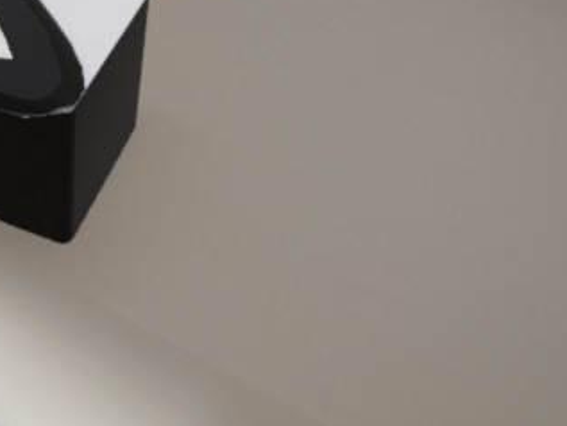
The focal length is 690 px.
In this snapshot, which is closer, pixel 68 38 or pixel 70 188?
pixel 68 38

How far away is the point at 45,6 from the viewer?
4.688 feet

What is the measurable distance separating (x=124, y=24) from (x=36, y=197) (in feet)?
1.444

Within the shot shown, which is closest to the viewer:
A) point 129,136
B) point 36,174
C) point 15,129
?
point 15,129

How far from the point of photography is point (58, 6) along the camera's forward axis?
1.438 m

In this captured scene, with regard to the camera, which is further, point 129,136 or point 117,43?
point 129,136

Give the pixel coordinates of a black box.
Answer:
(47, 201)

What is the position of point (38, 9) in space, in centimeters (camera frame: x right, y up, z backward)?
(-50.3, 41.2, -138.3)

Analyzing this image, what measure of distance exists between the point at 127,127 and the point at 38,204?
0.377m

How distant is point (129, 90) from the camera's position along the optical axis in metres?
1.717

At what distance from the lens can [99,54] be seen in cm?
138.9

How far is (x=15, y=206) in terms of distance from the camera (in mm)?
1602

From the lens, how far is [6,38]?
129.8cm

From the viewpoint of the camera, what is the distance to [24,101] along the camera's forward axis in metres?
1.256

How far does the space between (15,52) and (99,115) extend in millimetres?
267

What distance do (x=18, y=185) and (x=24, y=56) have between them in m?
0.352

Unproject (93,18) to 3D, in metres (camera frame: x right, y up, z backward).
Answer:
(-0.406, 0.408, -1.443)

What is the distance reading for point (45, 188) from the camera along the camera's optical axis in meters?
1.518
